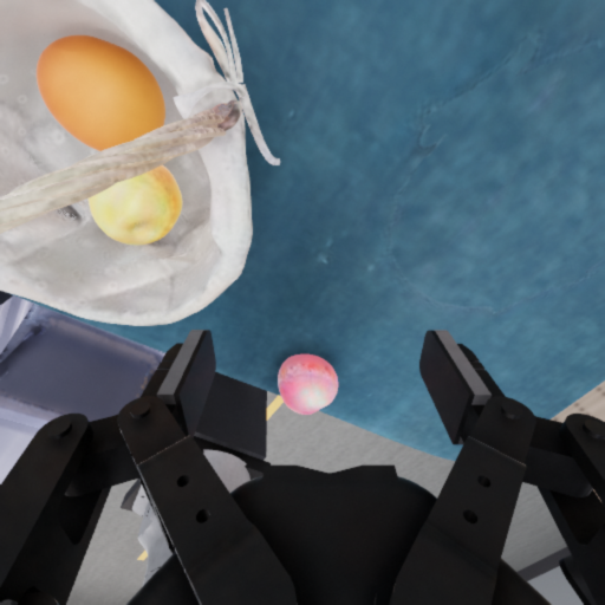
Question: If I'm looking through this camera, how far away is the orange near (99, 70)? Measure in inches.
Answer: 8.1

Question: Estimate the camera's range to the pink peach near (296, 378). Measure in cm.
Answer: 38.9

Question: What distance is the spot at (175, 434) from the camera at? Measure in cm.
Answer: 8.4

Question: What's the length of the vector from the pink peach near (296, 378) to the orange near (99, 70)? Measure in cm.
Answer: 32.0

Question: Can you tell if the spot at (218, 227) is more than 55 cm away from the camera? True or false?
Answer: false

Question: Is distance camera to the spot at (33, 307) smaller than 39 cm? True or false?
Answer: false

